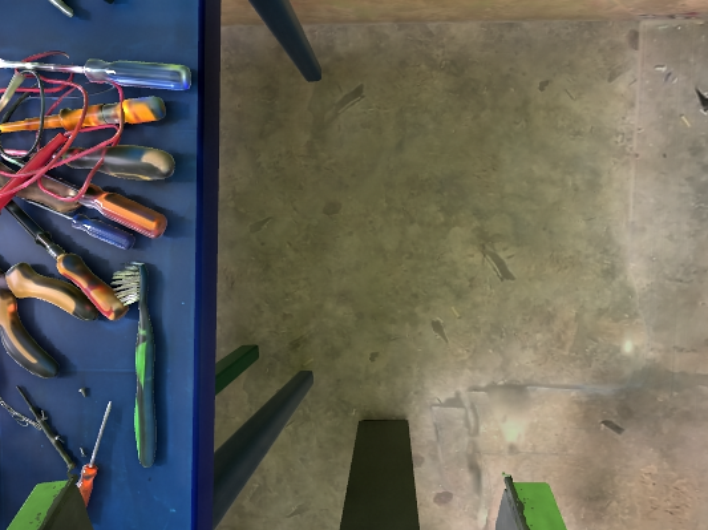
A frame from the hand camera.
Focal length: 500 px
Operator: How much does the wrist need to advance for the fingertips to be even with the translucent handled screwdriver @ (x=164, y=75)?
Robot: 0.390 m.
Operator: How far must I push the gripper forward so the fingertips line up with the spot at pixel (x=199, y=243)?
Robot: 0.349 m.
Operator: what is distance of the spot at pixel (x=165, y=177) to the camera
Robot: 0.450 m.
Operator: Is 0.65 m more than the distance from the fingertips to the spot at pixel (x=197, y=384)? (Y/N)
Robot: Y.
Operator: Camera view: the translucent handled screwdriver @ (x=164, y=75) left or right of the gripper?
Robot: Left.
